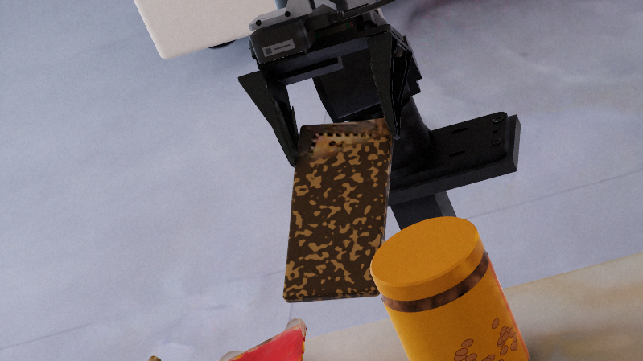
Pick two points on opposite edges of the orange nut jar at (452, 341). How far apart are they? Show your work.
True span ~ 7.5 cm
Endpoints: (409, 360), (513, 316)
Span in pixels = sqrt((513 - 409)**2 + (360 - 316)**2) = 113 px
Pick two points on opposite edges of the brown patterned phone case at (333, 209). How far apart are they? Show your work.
True span ~ 8.0 cm
Endpoints: (291, 206), (387, 214)
Span in pixels = sqrt((387 - 291)**2 + (214 - 206)**2) = 96 px
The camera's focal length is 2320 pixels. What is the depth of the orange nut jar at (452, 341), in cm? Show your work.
Depth = focal length * true span / span in pixels = 2320 * 7.5 / 113 = 154.0 cm
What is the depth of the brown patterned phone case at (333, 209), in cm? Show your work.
Depth = focal length * true span / span in pixels = 2320 * 8.0 / 96 = 193.3 cm
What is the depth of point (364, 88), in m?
1.993
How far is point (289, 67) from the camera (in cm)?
186.7
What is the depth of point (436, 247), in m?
1.525
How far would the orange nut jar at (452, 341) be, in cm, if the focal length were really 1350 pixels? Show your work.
Depth = focal length * true span / span in pixels = 1350 * 7.5 / 113 = 89.6 cm
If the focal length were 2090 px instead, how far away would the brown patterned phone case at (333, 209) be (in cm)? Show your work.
Depth = focal length * true span / span in pixels = 2090 * 8.0 / 96 = 174.2 cm
